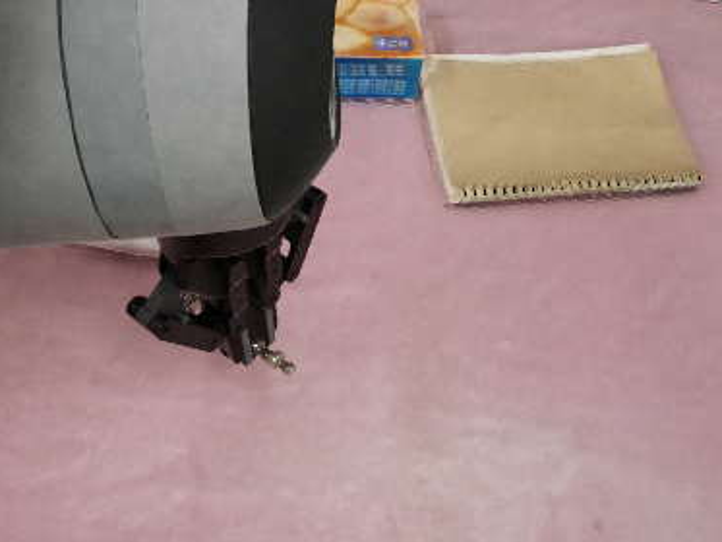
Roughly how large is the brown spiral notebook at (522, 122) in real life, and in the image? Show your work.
True size ~ 21.7 cm
Endpoints: (429, 129), (675, 112)
Size in the image = sqrt((675 - 429)**2 + (129 - 112)**2) = 247 px
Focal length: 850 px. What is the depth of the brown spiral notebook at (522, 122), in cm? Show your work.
Depth = focal length * true size / size in the image = 850 * 21.7 / 247 = 74.7 cm
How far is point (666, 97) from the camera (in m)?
0.733
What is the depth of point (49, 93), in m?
0.210
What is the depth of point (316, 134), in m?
0.238
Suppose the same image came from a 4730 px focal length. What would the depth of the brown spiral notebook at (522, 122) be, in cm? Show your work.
Depth = focal length * true size / size in the image = 4730 * 21.7 / 247 = 415.6 cm
